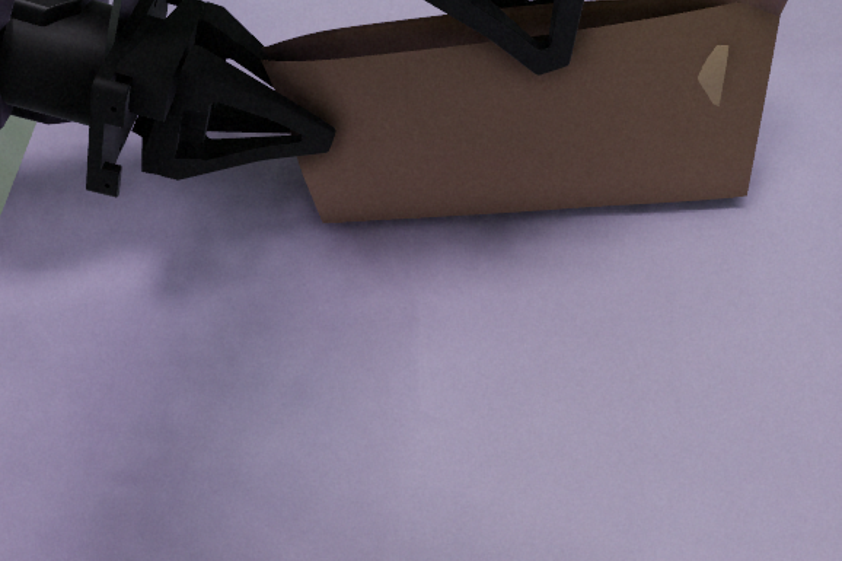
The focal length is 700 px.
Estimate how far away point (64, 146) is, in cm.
47.6
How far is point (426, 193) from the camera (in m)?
0.363
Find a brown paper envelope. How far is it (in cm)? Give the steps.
Location: (637, 69)
Endpoints: (324, 120), (766, 92)
Apparent size = sqrt((766 - 324)^2 + (120 - 92)^2) = 443 px
Real size ≈ 19.6 cm
Distance from the camera = focal length * real size / apparent size = 700 * 19.6 / 443 = 31.0 cm
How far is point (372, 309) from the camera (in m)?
0.356
